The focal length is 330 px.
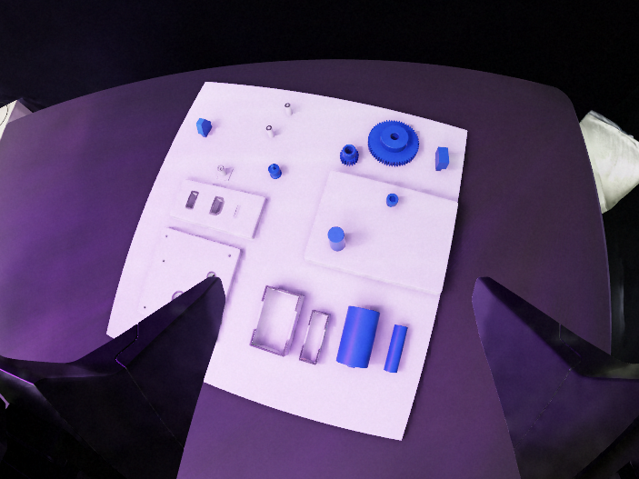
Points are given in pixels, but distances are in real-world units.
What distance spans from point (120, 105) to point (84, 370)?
1.845 ft

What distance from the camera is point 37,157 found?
0.466 metres

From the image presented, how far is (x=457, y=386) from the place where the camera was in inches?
12.33

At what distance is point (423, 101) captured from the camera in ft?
1.329

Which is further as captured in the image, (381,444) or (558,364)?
(381,444)

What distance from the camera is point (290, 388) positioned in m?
0.326

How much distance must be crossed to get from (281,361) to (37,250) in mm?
455

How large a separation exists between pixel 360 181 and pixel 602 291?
354 millimetres

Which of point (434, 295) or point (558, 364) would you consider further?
point (434, 295)

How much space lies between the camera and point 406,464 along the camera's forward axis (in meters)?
0.296

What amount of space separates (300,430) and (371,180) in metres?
0.289

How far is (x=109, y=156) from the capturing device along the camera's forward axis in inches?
17.17

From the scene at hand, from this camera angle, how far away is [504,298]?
0.083 meters

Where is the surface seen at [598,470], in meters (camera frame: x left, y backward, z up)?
(-0.057, -0.039, -0.049)

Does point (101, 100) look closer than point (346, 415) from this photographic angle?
No

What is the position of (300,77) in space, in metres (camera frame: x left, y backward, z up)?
(0.031, -0.433, 0.231)

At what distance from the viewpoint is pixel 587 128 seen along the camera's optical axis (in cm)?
83.5
